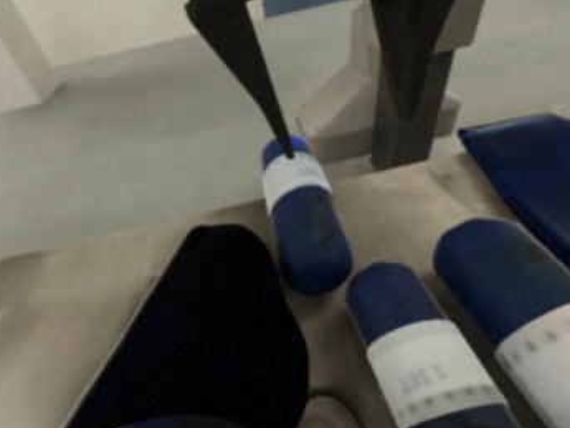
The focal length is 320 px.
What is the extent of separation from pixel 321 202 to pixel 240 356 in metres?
0.098

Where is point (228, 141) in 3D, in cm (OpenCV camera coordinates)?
(-34.7, -39.2, 173.0)

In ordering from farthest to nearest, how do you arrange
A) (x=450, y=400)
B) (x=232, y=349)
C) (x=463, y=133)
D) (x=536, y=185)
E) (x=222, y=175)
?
(x=222, y=175) → (x=463, y=133) → (x=536, y=185) → (x=232, y=349) → (x=450, y=400)

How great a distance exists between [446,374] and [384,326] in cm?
2.8

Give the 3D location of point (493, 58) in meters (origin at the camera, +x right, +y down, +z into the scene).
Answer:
(1.118, -0.879, 2.045)

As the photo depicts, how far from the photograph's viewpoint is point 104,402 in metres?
0.151

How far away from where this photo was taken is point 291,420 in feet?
0.476

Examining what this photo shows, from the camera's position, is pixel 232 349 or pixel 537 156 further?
pixel 537 156

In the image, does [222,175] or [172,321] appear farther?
[222,175]

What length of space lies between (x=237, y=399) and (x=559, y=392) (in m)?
0.122

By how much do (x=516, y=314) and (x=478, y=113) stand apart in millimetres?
1766

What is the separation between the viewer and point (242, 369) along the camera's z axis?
0.151 m

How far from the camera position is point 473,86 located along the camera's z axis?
1.845 metres

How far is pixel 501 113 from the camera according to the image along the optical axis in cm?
164.7

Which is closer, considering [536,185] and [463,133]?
[536,185]

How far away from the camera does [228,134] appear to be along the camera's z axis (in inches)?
70.04

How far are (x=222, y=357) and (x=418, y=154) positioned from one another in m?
0.927

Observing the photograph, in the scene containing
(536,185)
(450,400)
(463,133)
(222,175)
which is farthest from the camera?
(222,175)

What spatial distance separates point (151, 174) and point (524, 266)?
1663 millimetres

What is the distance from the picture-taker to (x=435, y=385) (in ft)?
0.437

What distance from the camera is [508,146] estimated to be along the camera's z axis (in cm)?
27.0

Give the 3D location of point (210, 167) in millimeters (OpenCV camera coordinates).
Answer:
(-408, -228, 1574)

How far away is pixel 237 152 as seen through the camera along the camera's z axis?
1.643m
